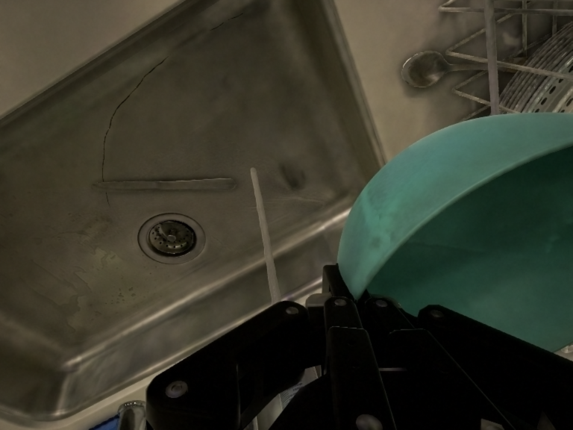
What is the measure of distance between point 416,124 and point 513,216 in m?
0.215

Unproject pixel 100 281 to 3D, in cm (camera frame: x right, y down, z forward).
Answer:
(-34.3, 12.3, 60.2)

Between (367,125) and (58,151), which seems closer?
(367,125)

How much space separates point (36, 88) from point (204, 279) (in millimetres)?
425

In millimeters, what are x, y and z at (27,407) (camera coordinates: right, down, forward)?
(-455, 339, 574)

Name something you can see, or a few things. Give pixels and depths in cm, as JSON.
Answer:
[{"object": "steel spoon", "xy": [425, 73], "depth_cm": 36.2}, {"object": "metal sink strainer", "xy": [178, 232], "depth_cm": 62.0}, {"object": "utensil", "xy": [133, 186], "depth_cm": 51.3}]

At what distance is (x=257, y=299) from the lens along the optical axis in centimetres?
56.8

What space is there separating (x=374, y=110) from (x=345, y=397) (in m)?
0.356

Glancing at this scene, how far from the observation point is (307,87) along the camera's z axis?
0.476m

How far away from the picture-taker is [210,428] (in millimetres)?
72

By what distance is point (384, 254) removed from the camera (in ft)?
0.394

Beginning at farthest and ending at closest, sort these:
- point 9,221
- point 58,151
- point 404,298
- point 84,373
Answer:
point 84,373
point 9,221
point 58,151
point 404,298

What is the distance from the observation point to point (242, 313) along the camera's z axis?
1.846 feet

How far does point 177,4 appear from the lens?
28.7 centimetres

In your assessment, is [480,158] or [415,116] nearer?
[480,158]

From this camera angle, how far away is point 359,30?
0.327 metres

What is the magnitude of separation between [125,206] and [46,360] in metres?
0.378

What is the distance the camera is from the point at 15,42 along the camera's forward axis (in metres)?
0.276
